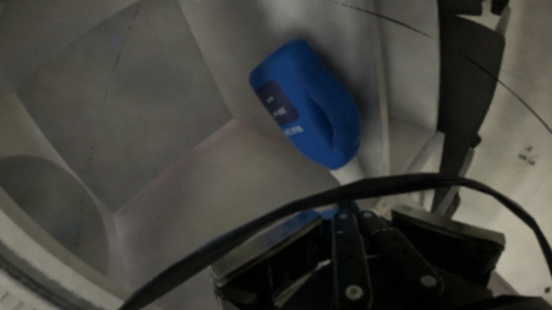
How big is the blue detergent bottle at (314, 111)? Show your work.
True size ≈ 9.6 cm
Endpoints: (269, 56), (353, 157)
Size in the image = √((353 - 269)² + (157 - 56)²) = 131 px
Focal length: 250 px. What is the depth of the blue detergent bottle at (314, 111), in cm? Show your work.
Distance = focal length · true size / size in the image = 250 · 9.6 / 131 = 18.3 cm
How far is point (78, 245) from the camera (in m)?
0.11
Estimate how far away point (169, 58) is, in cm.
30.5
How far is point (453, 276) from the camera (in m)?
0.07
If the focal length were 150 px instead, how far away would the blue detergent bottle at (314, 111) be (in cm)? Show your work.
Distance = focal length · true size / size in the image = 150 · 9.6 / 131 = 11.0 cm
